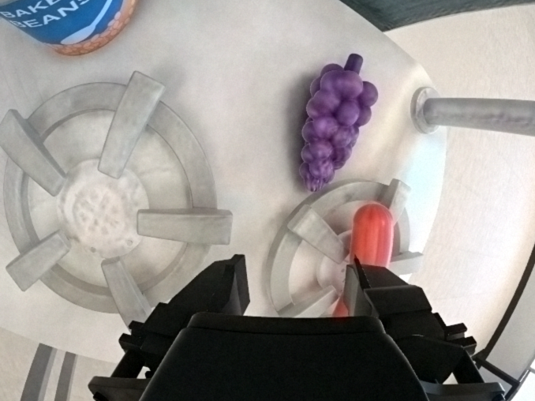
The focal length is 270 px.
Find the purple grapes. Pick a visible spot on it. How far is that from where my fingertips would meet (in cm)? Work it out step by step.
Where the fingertips would meet: at (297, 278), depth ≈ 10.1 cm
Purple grapes: at (334, 104), depth ≈ 13.3 cm
Ahead = object depth - fingertip depth = 13.3 - 10.1 = 3.2 cm
Right of the fingertips ≈ 1.9 cm
Down from the fingertips ≈ -7.8 cm
Distance = √(ahead² + right² + down²) = √(3.2² + 1.9² + (-7.8)²) = 8.6 cm
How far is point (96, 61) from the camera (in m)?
0.100
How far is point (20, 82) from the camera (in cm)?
7.9
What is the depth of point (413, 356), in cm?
4.4
